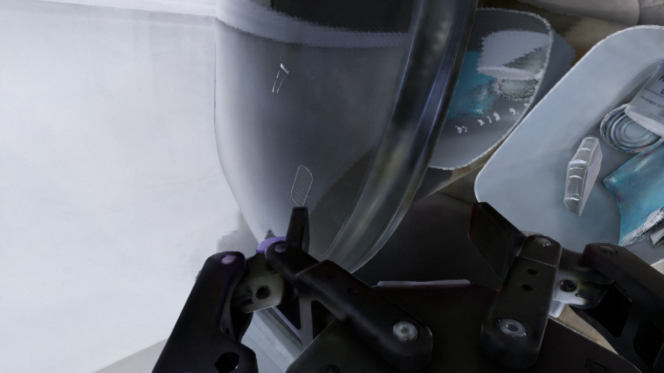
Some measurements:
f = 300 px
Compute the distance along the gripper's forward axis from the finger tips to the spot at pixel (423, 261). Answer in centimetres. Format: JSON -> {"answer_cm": 28.7}
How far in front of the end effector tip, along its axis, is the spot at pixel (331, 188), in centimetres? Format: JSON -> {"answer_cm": 3.8}
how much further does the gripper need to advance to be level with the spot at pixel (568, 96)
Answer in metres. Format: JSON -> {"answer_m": 0.252}
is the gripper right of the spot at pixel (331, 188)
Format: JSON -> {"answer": true}
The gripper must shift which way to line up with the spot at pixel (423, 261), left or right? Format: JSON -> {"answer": "right"}
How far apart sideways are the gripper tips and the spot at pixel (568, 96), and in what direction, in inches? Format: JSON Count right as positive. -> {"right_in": 10.8}
